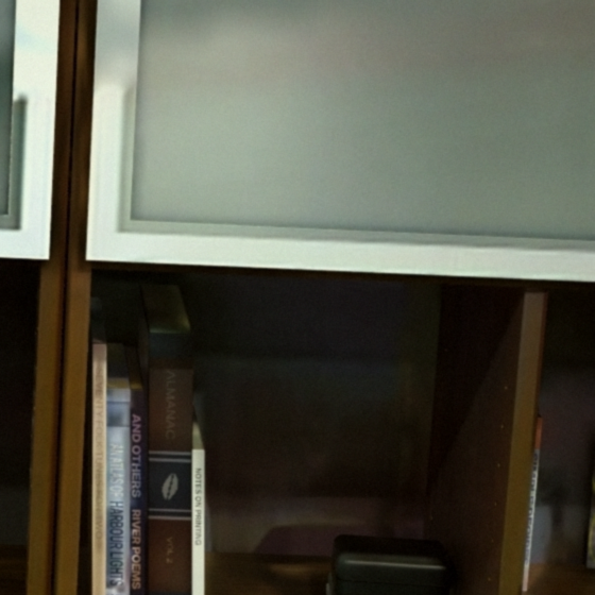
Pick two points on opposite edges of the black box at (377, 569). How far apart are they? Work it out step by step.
Actual size ≈ 10.5 cm
Opposite edges: (331, 566), (451, 574)
Size in the image = √((451 − 331)² + (574 − 566)²) = 120 px
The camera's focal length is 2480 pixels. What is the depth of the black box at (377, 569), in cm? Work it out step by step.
Depth = focal length × actual size / size in the image = 2480 × 10.5 / 120 = 217.0 cm
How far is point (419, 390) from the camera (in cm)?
232.8
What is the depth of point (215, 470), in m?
2.335
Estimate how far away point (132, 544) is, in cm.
210.8
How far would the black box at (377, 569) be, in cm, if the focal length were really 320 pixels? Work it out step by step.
Depth = focal length × actual size / size in the image = 320 × 10.5 / 120 = 28.0 cm
